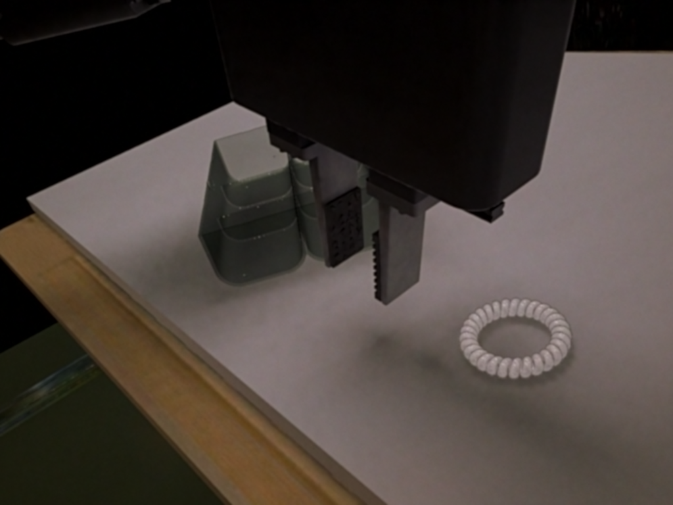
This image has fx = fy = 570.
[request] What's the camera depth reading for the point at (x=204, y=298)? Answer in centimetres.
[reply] 37.6 centimetres
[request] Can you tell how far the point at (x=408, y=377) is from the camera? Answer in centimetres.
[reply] 27.2 centimetres
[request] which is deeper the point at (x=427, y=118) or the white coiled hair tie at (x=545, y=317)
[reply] The white coiled hair tie at (x=545, y=317)
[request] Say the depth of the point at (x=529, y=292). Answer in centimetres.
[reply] 30.1 centimetres
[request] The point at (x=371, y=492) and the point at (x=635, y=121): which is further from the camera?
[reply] The point at (x=635, y=121)
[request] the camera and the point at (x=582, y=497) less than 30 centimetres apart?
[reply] Yes
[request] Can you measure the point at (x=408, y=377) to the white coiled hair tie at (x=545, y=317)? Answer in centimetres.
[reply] 7.1 centimetres
